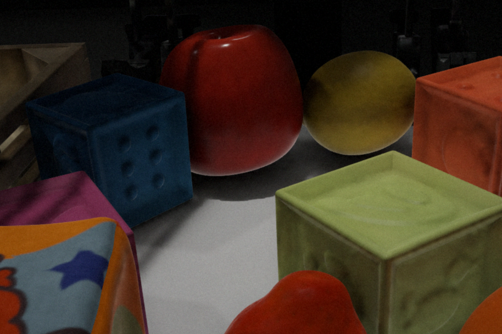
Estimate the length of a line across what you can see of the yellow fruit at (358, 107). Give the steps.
Real size ~ 5.3 cm
Edge pixels: (357, 154), (360, 51)
Apparent size = sqrt((360 - 357)**2 + (154 - 51)**2) = 103 px
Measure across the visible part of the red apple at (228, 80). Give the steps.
Real size ~ 7.6 cm
Edge pixels: (209, 29), (261, 167)
Apparent size = sqrt((261 - 209)**2 + (167 - 29)**2) = 147 px
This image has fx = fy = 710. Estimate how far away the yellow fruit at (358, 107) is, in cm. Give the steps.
Depth = focal length * real size / apparent size = 710 * 5.3 / 103 = 36.5 cm
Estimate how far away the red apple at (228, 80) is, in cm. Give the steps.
Depth = focal length * real size / apparent size = 710 * 7.6 / 147 = 36.7 cm
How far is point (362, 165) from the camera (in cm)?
25.3
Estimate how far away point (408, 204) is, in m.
0.227
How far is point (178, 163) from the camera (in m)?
0.343
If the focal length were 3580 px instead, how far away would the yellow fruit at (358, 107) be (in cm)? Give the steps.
Depth = focal length * real size / apparent size = 3580 * 5.3 / 103 = 184.2 cm
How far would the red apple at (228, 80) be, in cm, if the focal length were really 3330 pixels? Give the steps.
Depth = focal length * real size / apparent size = 3330 * 7.6 / 147 = 172.2 cm
